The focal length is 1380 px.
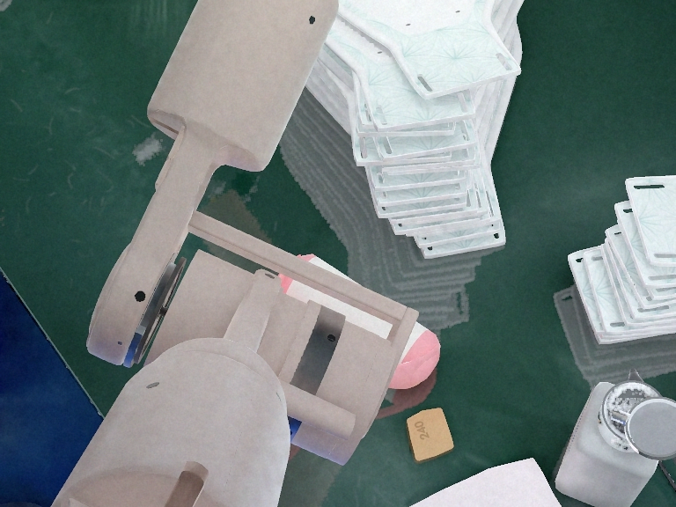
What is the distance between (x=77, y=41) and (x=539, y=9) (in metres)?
0.39

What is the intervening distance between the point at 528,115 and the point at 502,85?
0.108 ft

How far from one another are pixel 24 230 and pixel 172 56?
44.6 centimetres

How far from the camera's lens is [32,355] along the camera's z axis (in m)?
1.84

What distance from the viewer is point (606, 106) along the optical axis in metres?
1.13

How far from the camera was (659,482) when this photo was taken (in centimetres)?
99.6

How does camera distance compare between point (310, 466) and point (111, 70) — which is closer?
point (310, 466)

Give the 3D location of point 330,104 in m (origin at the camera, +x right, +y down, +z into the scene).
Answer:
(-0.006, -0.114, 1.057)

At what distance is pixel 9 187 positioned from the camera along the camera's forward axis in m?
1.10

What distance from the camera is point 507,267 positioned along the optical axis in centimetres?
106.9

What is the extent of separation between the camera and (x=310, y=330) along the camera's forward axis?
0.65 m

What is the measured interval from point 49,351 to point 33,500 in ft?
0.66

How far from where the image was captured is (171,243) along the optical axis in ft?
2.13

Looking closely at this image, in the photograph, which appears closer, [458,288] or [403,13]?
[403,13]

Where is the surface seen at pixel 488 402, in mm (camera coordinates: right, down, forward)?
(111, 110, 1022)

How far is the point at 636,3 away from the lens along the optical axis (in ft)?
3.85

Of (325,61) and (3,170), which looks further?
(3,170)
